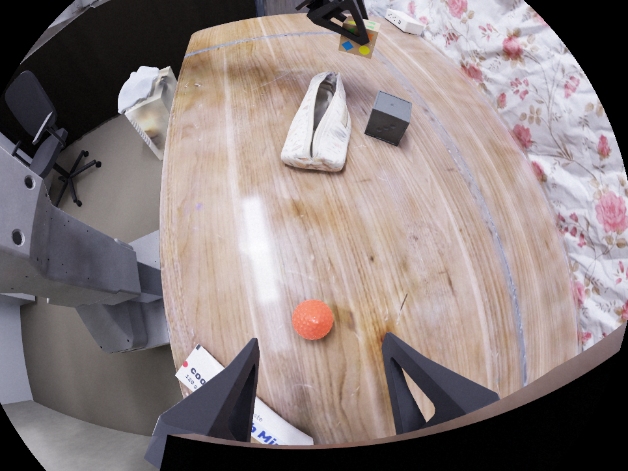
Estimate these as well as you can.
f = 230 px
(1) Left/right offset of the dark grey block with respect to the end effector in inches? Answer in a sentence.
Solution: The TCP must translate sideways to align with the dark grey block, by 4 inches to the right.
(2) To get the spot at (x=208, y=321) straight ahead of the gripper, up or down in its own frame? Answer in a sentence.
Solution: For pointing at the spot at (x=208, y=321), the required vertical shift in the gripper frame is down.
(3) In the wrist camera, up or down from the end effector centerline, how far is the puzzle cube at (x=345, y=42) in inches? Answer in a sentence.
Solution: In the tool frame, the up-or-down offset from the tool line to the puzzle cube at (x=345, y=42) is 11 inches up.
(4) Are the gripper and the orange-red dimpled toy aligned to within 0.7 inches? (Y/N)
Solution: N.
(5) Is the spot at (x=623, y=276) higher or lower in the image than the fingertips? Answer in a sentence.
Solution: In the image, the spot at (x=623, y=276) appears higher than the fingertips.
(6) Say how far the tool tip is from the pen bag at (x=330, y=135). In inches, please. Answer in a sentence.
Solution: Distance from the claw tips to the pen bag is estimated at 10 inches.
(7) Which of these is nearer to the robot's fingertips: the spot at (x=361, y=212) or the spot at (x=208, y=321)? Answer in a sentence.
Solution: Considering the spot at (x=361, y=212) and the spot at (x=208, y=321), the one nearest the gripper tips turns out to be the spot at (x=208, y=321).
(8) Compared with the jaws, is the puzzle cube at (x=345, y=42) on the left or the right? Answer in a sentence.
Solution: For alignment with the puzzle cube at (x=345, y=42), the direction of travel is right.
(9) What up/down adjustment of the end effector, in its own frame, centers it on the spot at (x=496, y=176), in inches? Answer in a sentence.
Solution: The TCP, moving up or down in the tool frame to center on the spot at (x=496, y=176), needs to go 4 inches up.
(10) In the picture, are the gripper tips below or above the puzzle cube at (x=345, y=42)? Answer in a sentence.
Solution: The gripper tips appear below the puzzle cube at (x=345, y=42) in the picture.
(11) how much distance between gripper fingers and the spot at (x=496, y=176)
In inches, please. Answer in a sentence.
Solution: The gap from the gripper tips to the spot at (x=496, y=176) is around 17 inches.
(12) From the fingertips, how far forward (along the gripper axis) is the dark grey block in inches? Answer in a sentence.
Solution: Moving straight along its axis, the tool tip reaches the level of the dark grey block after 9 inches.
